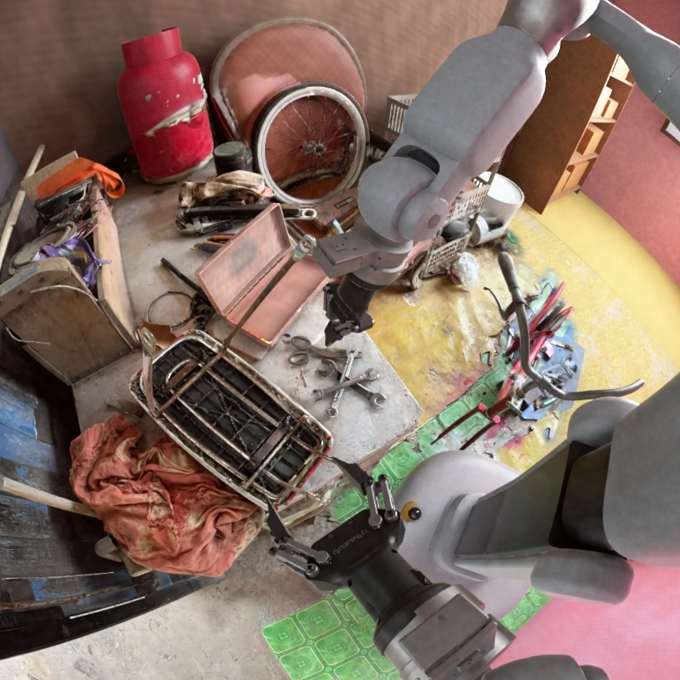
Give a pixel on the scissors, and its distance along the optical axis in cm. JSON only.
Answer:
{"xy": [325, 353], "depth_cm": 64.4}

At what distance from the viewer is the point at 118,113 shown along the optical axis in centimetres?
81.8

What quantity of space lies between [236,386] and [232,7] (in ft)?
3.944

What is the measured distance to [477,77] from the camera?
25.7cm

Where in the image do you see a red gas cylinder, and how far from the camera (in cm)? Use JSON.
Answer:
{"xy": [152, 103], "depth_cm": 68.8}

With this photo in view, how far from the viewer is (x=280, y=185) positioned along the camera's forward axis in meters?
1.292

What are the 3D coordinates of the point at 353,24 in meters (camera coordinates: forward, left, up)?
(0.956, -0.057, 1.245)

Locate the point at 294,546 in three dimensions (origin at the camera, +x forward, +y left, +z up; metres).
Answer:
(0.243, 0.037, -0.167)

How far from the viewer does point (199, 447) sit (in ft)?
1.571

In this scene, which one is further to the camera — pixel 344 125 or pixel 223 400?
pixel 344 125

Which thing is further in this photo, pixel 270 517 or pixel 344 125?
pixel 344 125

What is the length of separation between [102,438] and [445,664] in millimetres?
621

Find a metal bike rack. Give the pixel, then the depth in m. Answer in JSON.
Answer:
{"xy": [224, 391], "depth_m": 0.547}

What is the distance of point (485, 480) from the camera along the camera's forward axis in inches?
37.24

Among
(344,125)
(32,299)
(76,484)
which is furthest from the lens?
(344,125)

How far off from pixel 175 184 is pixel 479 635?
120.8 cm

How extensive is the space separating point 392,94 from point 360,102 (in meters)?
0.330

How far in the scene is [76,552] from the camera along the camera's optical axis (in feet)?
1.424

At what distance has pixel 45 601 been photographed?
9.12 inches

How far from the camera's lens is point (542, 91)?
26.1 cm
